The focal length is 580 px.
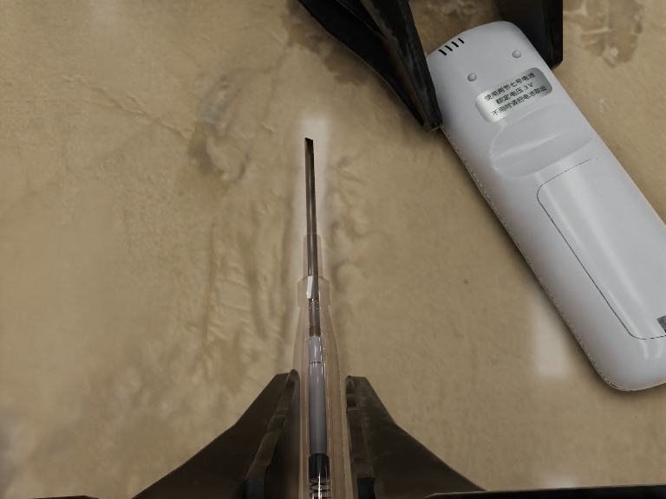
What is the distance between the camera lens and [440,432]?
20.1cm

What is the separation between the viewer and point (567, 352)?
20.5 centimetres

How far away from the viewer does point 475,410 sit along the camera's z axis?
7.96 inches

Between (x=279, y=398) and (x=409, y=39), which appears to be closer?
(x=279, y=398)

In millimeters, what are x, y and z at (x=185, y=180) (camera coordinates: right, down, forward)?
(-59, -27, 231)

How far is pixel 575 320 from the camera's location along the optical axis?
0.649 ft

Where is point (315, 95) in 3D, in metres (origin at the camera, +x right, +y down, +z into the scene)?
(-0.007, -0.063, 0.237)

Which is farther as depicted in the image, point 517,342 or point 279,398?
point 517,342

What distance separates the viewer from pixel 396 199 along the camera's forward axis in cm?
22.3

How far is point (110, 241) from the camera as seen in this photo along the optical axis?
0.744ft

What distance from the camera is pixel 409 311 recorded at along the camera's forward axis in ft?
0.696

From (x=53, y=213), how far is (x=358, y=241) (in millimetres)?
122

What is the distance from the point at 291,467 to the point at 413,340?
9.6 centimetres

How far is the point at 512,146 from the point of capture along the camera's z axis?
8.15 inches

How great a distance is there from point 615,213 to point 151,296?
0.167 m

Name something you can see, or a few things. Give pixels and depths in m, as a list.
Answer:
- white remote control (500, 149): 0.207 m
- white battery cover (624, 249): 0.190 m

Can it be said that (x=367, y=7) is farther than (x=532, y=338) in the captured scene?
No

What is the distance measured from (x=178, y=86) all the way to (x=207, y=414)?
133 mm
